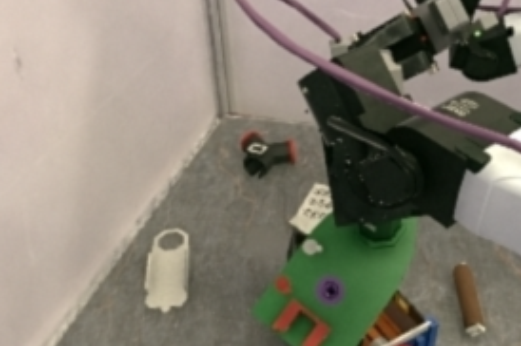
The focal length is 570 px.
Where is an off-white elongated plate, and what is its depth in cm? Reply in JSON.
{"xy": [173, 270], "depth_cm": 92.4}
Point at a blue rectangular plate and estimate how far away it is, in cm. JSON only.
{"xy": [413, 339], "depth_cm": 67.2}
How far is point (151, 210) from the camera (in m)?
1.092
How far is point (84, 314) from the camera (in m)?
0.869
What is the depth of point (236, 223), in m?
1.011
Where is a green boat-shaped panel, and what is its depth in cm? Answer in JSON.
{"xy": [354, 269], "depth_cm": 62.6}
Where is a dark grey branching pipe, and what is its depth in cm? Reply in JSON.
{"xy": [276, 153], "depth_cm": 111.0}
